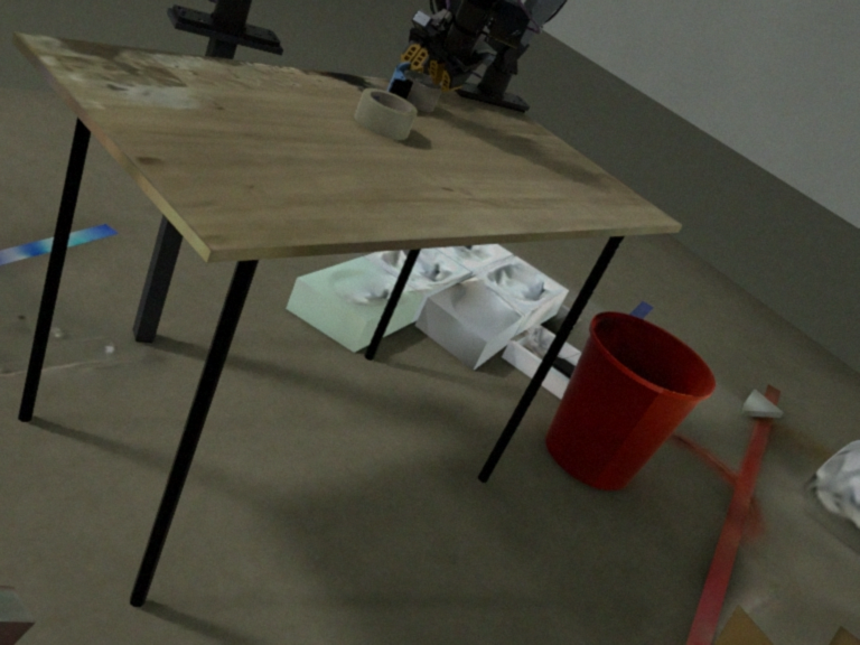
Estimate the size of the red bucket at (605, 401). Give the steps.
True size ≈ 45.3 cm
Edge pixels: (555, 460), (671, 334)
Apparent size = √((671 − 555)² + (460 − 334)²) = 171 px
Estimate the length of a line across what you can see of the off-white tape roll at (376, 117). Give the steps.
True size ≈ 10.0 cm
Edge pixels: (358, 103), (412, 124)
Apparent size = √((412 − 358)² + (124 − 103)²) = 58 px
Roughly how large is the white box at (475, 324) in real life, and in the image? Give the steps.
True size ≈ 26.2 cm
Edge pixels: (435, 293), (503, 346)
Apparent size = √((503 − 435)² + (346 − 293)²) = 86 px
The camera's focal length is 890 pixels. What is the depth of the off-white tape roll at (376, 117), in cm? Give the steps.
Depth = focal length × true size ÷ apparent size = 890 × 10.0 ÷ 58 = 153.4 cm
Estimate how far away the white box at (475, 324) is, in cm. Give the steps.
Depth = focal length × true size ÷ apparent size = 890 × 26.2 ÷ 86 = 271.1 cm
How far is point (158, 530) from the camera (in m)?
1.370
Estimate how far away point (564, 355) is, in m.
2.707
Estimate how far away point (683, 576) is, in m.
2.083
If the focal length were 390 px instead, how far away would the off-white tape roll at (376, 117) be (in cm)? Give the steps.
Depth = focal length × true size ÷ apparent size = 390 × 10.0 ÷ 58 = 67.2 cm
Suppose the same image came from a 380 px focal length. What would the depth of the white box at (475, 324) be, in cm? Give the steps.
Depth = focal length × true size ÷ apparent size = 380 × 26.2 ÷ 86 = 115.8 cm
